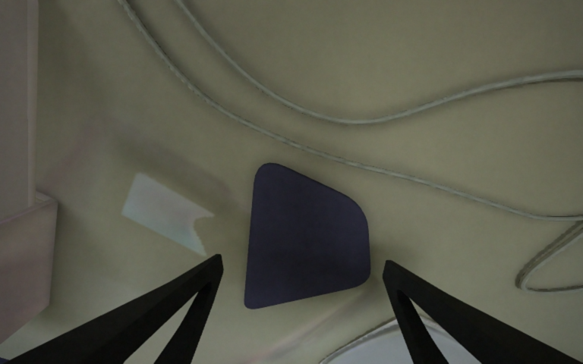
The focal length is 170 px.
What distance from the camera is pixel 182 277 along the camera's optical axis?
7.6 cm

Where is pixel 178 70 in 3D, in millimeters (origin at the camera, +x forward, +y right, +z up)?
(86, -57, 56)

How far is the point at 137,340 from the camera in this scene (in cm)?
5.3

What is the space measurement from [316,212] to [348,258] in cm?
5.1

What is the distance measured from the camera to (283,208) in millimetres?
118

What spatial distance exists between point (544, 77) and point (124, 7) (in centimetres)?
19.6

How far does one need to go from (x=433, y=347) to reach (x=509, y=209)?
10.3 cm

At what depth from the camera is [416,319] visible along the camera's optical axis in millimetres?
82

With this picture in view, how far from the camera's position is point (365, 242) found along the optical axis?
0.13 m

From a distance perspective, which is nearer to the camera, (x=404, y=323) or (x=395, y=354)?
(x=404, y=323)

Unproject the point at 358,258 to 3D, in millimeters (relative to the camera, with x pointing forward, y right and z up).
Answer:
(135, 53, -60)

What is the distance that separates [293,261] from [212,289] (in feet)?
0.21

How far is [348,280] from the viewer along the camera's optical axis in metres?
0.15

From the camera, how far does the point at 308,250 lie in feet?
0.44

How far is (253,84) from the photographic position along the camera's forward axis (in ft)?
0.29

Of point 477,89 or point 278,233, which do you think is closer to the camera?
point 477,89

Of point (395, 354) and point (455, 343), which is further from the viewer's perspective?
point (395, 354)
